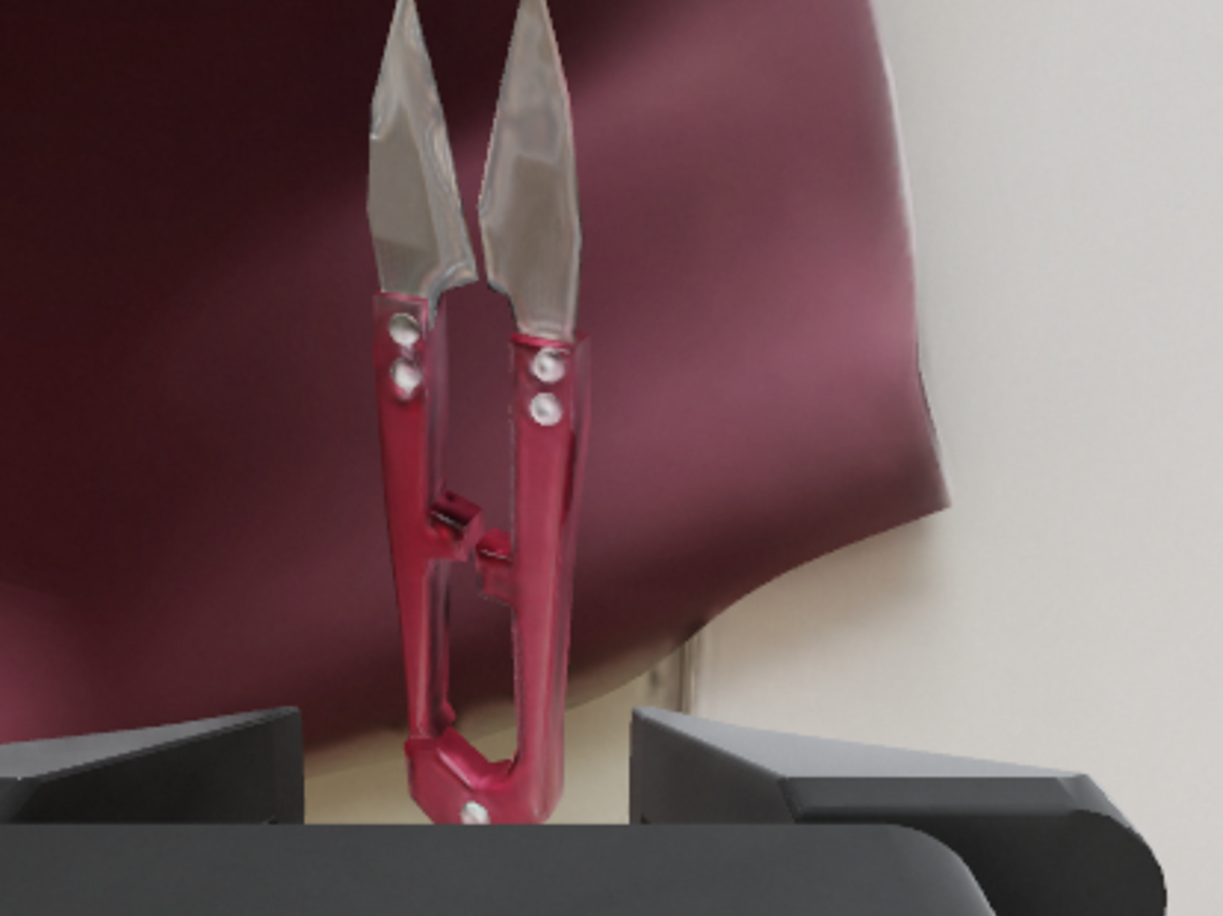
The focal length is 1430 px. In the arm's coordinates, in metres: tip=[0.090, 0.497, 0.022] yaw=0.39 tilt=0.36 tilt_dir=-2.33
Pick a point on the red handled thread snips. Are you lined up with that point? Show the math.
Red handled thread snips: pixel (542, 554)
Where the gripper would land: (533, 661)
Offset right in the image ≈ 0.004 m
Offset up in the image ≈ 0.019 m
Image right, in the arm's axes = (cos(yaw), sin(yaw)) = (cos(0.39), sin(0.39)) = (0.925, 0.380)
Image up, in the arm's axes = (-sin(yaw), cos(yaw)) = (-0.380, 0.925)
Move = offset right × image right + offset up × image up = 0.004 × (0.925, 0.380) + 0.019 × (-0.380, 0.925) = (-0.004, 0.019) m
New position = tip + move = (0.090, 0.497) + (-0.004, 0.019) = (0.086, 0.516) m
Distance to move = √((-0.004)² + 0.019²) = 0.019 m
Lined up (within 0.02 m)? 0.019 < 0.02, so yes
